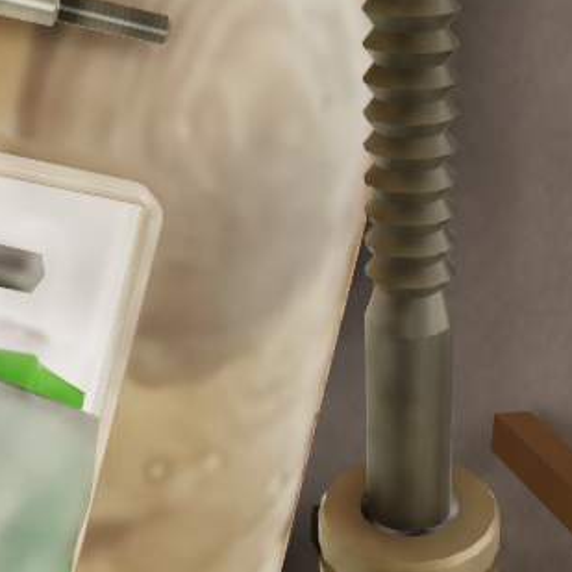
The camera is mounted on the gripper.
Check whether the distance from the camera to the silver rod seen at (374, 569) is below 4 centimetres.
No.

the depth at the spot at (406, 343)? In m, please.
0.074 metres.

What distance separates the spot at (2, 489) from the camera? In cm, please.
17.7 centimetres.

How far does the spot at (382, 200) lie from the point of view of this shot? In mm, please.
71 millimetres.

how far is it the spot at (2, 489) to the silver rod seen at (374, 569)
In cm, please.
11.3 centimetres.

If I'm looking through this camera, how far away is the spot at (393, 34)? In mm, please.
65 millimetres.

